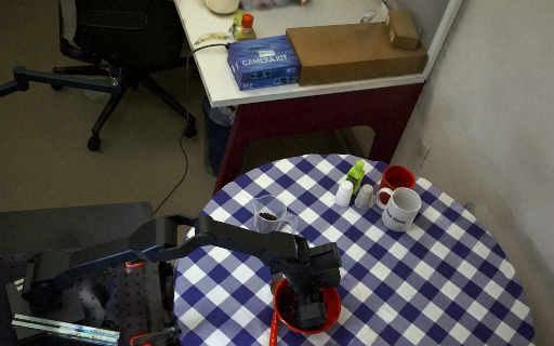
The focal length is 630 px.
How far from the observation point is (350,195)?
1725 millimetres

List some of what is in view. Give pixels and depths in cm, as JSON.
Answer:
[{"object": "blue carton", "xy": [262, 65], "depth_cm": 199.2}, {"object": "clear measuring cup", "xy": [280, 213], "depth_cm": 165.2}, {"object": "white shaker", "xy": [343, 191], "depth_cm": 171.9}, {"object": "small carton", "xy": [407, 34], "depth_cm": 210.7}, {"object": "red bowl", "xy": [332, 297], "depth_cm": 151.9}, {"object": "white mug", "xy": [397, 218], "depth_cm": 168.3}]

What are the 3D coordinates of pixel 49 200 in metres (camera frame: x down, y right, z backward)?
(0.110, -0.911, -2.517)

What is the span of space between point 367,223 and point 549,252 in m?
0.522

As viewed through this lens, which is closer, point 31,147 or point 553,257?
point 553,257

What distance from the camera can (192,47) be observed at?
2.112 metres

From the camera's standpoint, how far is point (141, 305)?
4.703ft

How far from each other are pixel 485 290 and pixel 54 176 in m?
1.767

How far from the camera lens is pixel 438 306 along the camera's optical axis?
5.227 ft

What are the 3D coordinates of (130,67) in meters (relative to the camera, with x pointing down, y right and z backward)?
(-0.419, -0.582, -2.501)

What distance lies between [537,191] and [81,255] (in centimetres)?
124.0

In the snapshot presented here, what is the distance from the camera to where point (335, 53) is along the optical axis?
2065mm

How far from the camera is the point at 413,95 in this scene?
2246 mm

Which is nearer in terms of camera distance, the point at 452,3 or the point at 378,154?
the point at 452,3

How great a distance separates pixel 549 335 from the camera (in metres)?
1.814

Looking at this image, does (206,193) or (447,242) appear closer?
(447,242)

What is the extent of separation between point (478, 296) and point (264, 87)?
35.78 inches

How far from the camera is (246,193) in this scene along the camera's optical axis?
1736mm
